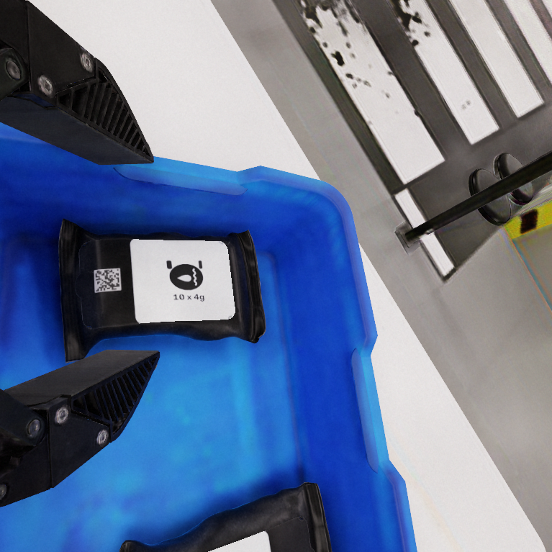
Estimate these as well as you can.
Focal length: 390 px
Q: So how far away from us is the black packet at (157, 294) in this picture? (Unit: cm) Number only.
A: 24
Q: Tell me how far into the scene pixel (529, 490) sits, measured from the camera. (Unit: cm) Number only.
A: 149
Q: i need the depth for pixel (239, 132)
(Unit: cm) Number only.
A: 36
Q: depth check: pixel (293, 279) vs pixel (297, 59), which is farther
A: pixel (297, 59)
